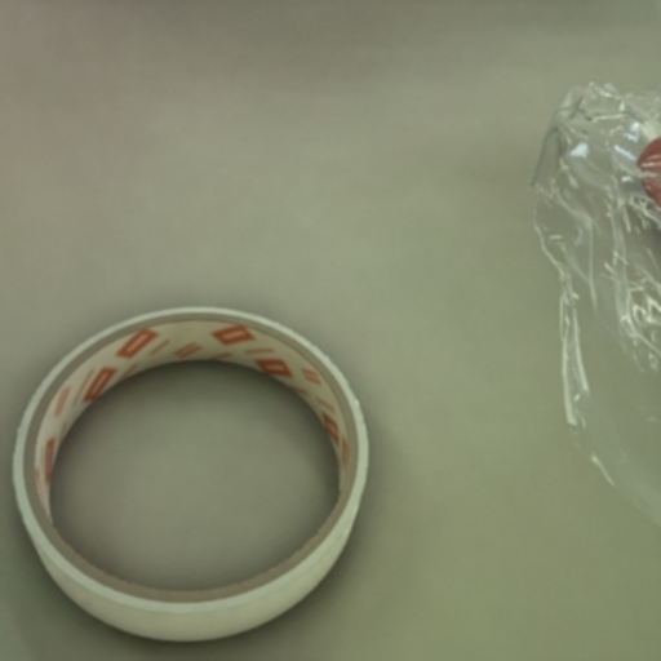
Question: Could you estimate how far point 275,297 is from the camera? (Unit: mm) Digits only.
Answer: 240

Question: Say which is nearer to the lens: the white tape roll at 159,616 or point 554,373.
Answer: white tape roll at 159,616

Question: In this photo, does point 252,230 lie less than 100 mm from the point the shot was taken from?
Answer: nope

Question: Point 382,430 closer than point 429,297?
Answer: yep

